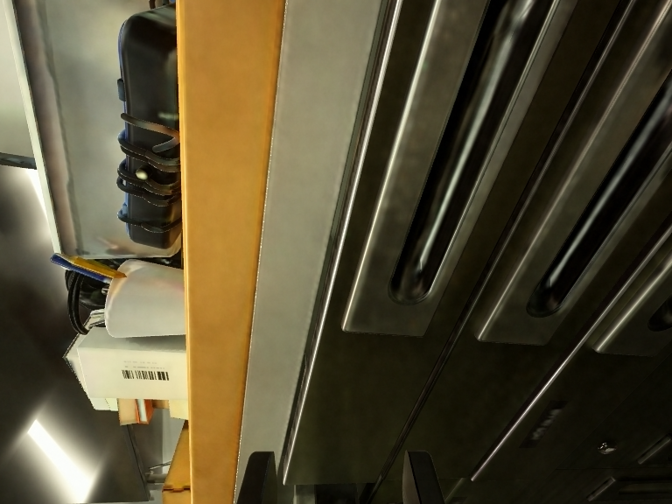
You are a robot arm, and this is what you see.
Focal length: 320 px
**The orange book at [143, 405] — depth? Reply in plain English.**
The orange book at [143, 405] has a depth from the camera of 0.528 m.

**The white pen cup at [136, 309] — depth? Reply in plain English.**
The white pen cup at [136, 309] has a depth from the camera of 0.285 m.

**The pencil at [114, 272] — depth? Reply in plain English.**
The pencil at [114, 272] has a depth from the camera of 0.284 m.

